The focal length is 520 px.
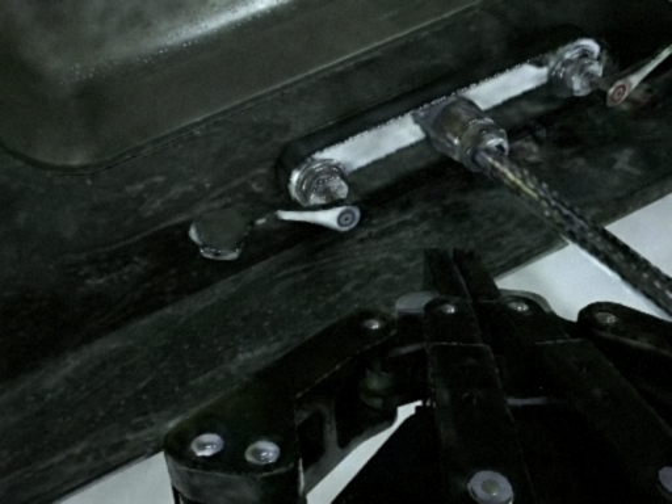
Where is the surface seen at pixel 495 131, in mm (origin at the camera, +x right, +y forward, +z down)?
(101, 330, -76)

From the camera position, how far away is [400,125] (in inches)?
13.67

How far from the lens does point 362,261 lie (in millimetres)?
375

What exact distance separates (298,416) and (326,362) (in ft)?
0.041

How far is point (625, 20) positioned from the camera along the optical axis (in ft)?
1.304

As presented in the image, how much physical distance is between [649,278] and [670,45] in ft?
0.654

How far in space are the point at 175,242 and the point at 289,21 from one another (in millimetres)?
191

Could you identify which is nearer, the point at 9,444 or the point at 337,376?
the point at 337,376

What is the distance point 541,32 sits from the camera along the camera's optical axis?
1.224ft

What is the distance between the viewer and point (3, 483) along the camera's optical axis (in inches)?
12.41

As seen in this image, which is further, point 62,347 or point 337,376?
point 62,347

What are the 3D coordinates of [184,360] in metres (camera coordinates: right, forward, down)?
(-0.102, 0.349, 0.073)

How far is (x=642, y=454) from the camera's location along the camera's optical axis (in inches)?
2.95

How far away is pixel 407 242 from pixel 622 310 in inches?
10.25

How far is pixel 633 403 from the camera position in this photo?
8.5cm

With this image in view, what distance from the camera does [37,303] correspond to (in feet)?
1.130

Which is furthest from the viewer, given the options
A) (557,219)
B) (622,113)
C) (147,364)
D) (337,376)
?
(622,113)
